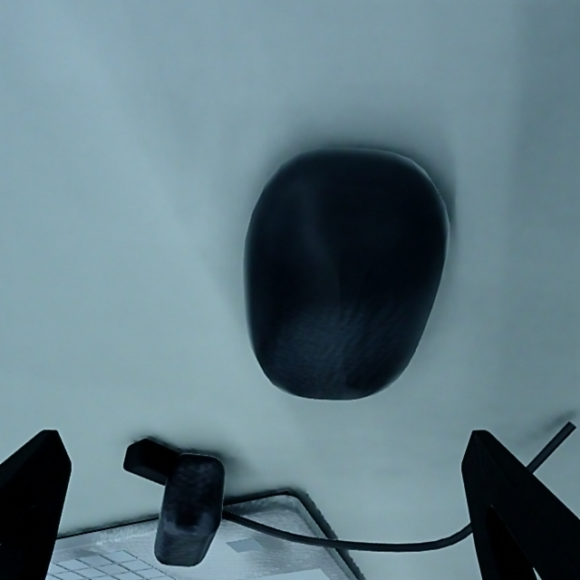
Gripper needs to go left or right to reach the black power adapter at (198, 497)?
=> Left
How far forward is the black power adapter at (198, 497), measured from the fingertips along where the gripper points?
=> Roughly 6.5 centimetres
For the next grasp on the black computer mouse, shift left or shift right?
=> Right
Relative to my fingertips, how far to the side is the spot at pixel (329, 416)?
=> 2.4 centimetres right
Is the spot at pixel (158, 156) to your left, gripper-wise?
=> Yes
